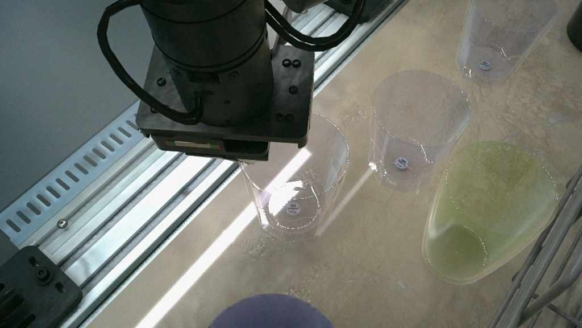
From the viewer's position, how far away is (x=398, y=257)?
46.5 cm

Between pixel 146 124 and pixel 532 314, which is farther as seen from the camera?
pixel 146 124

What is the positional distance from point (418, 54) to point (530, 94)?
125 millimetres

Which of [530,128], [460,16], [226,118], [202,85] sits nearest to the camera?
[202,85]

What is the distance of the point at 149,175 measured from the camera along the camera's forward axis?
19.94 inches

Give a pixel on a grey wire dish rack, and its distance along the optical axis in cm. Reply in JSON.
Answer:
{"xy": [541, 262], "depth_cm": 29.7}

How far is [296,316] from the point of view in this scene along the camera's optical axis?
13.26 inches

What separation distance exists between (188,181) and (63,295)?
14.4cm

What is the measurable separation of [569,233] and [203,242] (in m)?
0.328

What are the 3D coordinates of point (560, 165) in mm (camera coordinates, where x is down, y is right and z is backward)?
(2, 262, -521)

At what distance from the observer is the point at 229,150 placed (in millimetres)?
328

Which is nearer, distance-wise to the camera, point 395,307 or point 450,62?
point 395,307

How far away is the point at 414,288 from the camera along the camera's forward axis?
0.451 m

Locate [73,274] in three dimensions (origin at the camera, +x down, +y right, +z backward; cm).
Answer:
(9.3, -18.4, -45.2)

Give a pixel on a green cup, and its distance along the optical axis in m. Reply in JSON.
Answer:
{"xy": [468, 225], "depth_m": 0.360}

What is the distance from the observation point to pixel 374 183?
0.505m

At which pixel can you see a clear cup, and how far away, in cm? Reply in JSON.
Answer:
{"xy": [410, 137], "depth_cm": 52.2}

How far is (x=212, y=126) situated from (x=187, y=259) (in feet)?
0.611

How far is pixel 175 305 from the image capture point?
0.438 m

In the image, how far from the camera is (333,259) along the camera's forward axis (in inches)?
18.24
